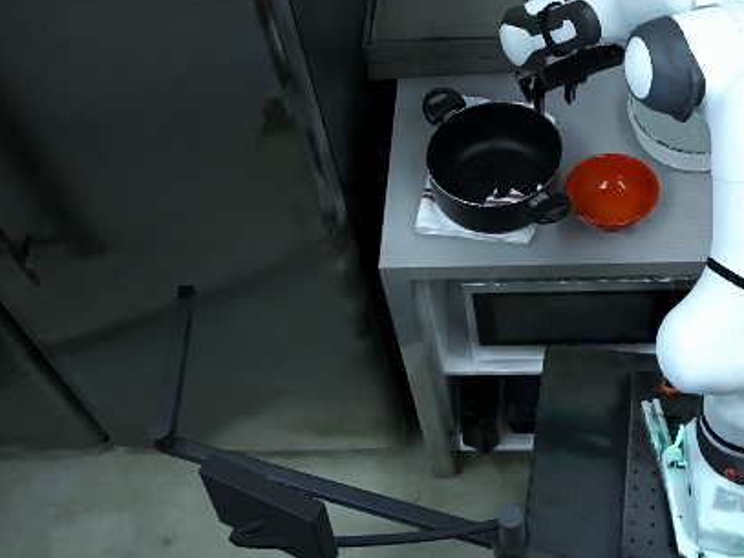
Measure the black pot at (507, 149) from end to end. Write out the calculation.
Physical size ≈ 24.9 cm
Edge pixels: (426, 163), (562, 155)
Size in pixels = sqrt((562 - 426)^2 + (163 - 155)^2) = 136 px
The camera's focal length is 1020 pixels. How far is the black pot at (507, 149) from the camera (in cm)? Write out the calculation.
Distance = focal length * physical size / size in pixels = 1020 * 24.9 / 136 = 186.8 cm
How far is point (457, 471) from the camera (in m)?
2.56
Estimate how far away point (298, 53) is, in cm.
155.1
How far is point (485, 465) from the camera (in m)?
2.56
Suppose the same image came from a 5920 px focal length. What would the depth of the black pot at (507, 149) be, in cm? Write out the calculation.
Distance = focal length * physical size / size in pixels = 5920 * 24.9 / 136 = 1083.9 cm
